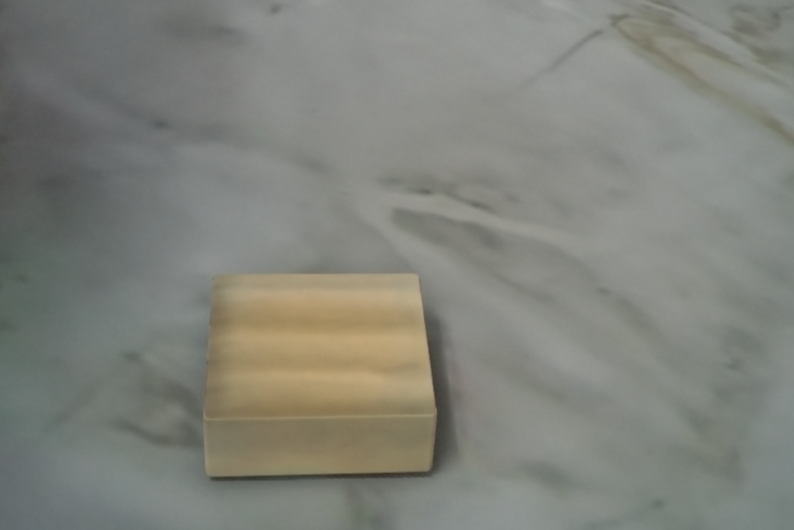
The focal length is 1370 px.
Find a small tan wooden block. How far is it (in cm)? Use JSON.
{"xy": [265, 415], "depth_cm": 18.4}
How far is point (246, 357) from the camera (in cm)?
19.3
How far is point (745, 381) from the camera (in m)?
0.218
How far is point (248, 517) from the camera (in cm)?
18.6
